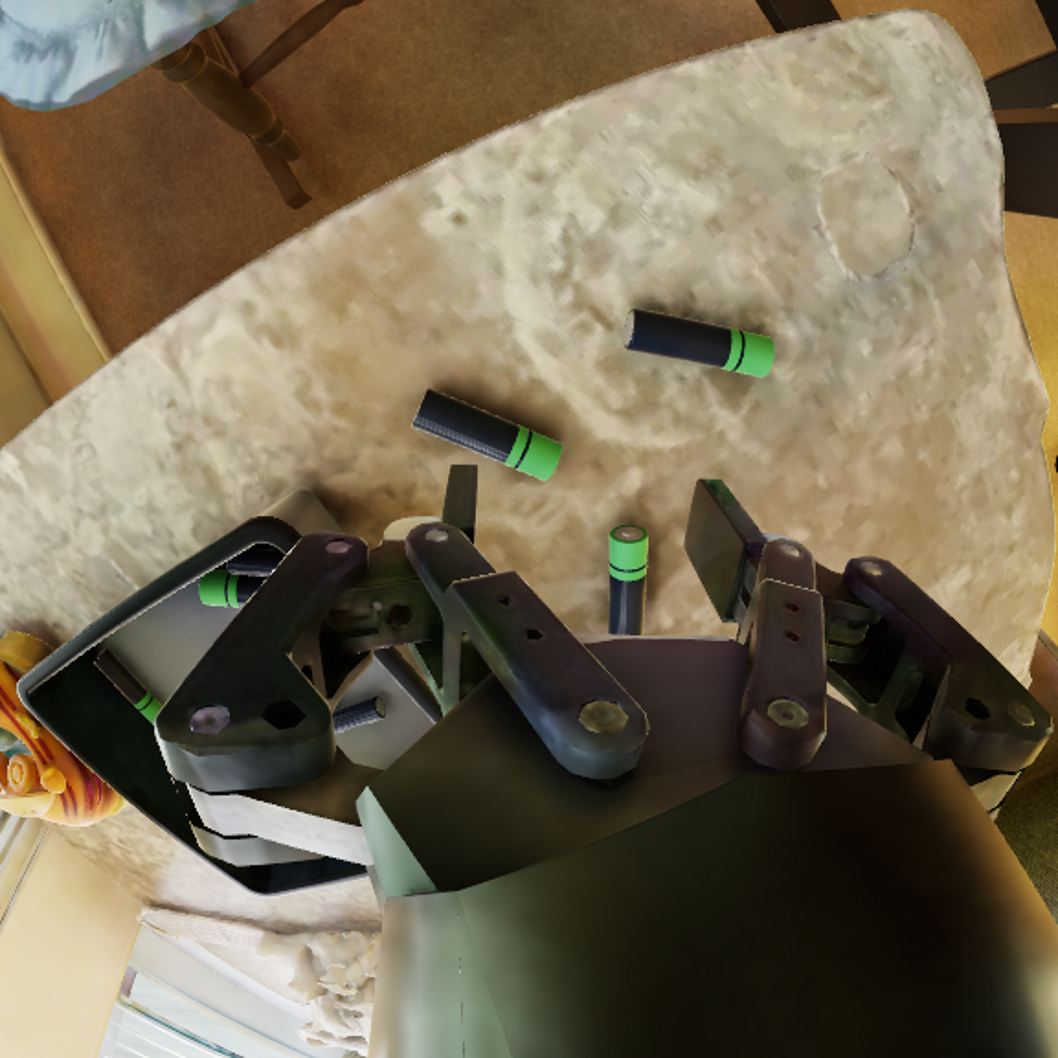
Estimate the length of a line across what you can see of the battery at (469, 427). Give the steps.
Real size ≈ 4.9 cm
Endpoints: (418, 406), (558, 463)
Apparent size = √((558 - 418)² + (463 - 406)²) = 151 px
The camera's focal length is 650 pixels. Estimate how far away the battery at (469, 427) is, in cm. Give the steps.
Distance from the camera = focal length × real size / apparent size = 650 × 4.9 / 151 = 21.1 cm
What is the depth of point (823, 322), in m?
0.198
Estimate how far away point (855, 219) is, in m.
0.180
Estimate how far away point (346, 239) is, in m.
0.192
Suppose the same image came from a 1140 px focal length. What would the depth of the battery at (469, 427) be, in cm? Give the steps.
Distance from the camera = focal length × real size / apparent size = 1140 × 4.9 / 151 = 37.0 cm
